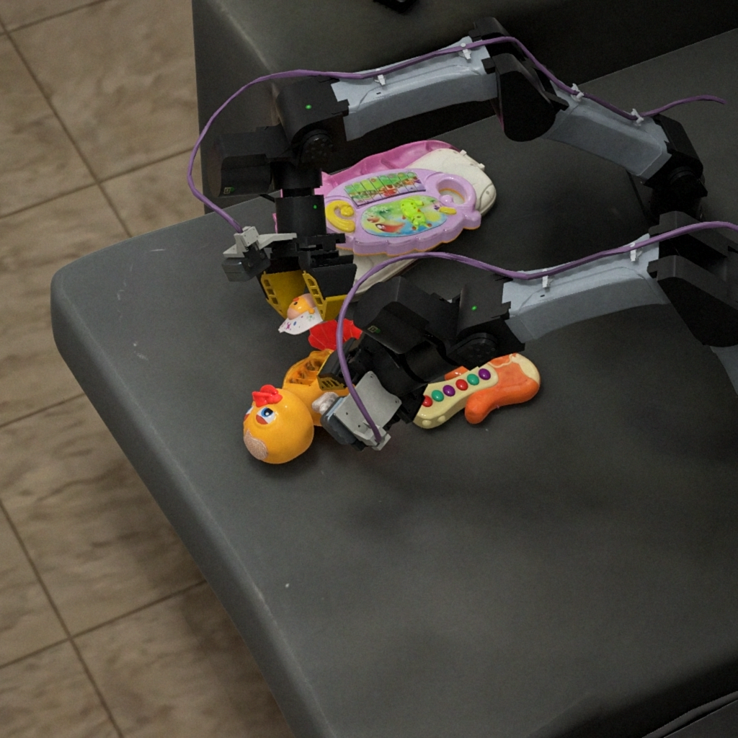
Query: what depth is the lilac toy piano @ column 391, row 225 at
(Unit: metres) Roughly is fine. Digits only.
Result: 2.9
Query: what depth is the spot at column 196, row 309 at
(Unit: metres) Roughly is fine. Digits only.
Result: 2.9
Query: what depth is the spot at column 184, row 534 at
(Unit: metres) Roughly is fine. Digits only.
Result: 2.8
Query: what depth is the white round duckling toy @ column 302, row 308 at
(Unit: metres) Roughly is fine. Digits only.
Result: 2.8
Query: what depth is the spot at column 83, row 662 at
(Unit: metres) Roughly is fine. Digits only.
Result: 3.1
Query: what depth is the spot at column 581, row 721 at
(Unit: metres) Roughly is fine. Digits only.
Result: 2.6
Query: How much distance separates the camera from the spot at column 176, row 623? (Unit: metres) Roughly is fine. Digits only.
Result: 3.2
Query: what is distance of the spot at column 4, row 705 to the camera
(Unit: metres) Roughly is fine. Digits only.
Result: 3.1
